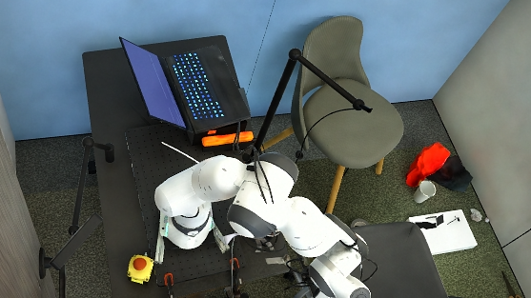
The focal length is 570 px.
- Distance (the red-orange cloth at x=431, y=160, the clamp at x=237, y=294): 1.5 m
- longest side of the red-orange cloth at x=431, y=160: 0.3 m
- farther from viewpoint the red-orange cloth at x=431, y=160 vs the clamp at x=237, y=294: The red-orange cloth
